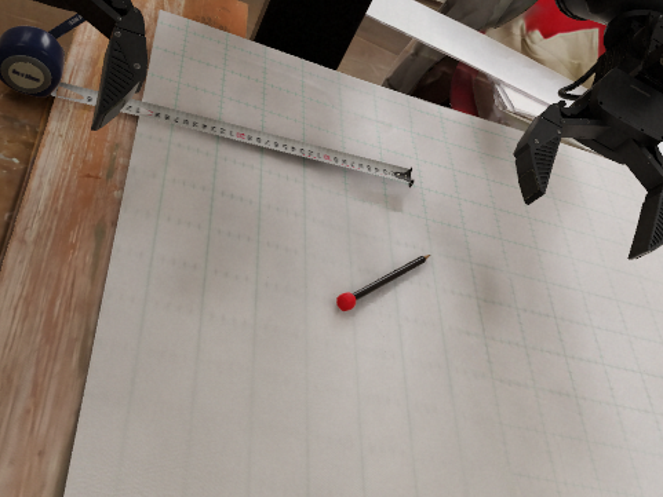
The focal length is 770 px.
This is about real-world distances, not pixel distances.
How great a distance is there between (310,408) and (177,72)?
41.6 centimetres

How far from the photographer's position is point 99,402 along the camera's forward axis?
1.881 ft

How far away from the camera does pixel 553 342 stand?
2.723 ft

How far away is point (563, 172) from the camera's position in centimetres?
104.5

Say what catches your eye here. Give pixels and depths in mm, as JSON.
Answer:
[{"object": "blue tape measure", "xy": [21, 68], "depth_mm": 712}, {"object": "long white board", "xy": [527, 80], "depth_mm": 1578}, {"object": "black pencil", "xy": [414, 265], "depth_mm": 804}]

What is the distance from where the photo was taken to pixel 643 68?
0.742m

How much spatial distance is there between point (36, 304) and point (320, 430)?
0.254m

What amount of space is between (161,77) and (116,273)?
0.902 feet

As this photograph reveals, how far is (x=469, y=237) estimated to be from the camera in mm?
883

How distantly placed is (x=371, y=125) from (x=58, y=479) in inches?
22.50

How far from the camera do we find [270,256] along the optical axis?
739 mm

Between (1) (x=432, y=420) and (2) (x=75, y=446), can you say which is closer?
(2) (x=75, y=446)

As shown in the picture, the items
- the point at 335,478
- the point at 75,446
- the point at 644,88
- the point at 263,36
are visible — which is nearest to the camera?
the point at 75,446

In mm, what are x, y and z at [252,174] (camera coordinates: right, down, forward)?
(-82, -77, 799)

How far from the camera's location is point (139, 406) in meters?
0.585

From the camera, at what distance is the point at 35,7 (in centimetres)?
193.9

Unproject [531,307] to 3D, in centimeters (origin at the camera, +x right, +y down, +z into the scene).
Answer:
(21.8, 6.5, 85.0)

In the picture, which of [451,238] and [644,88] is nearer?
[644,88]
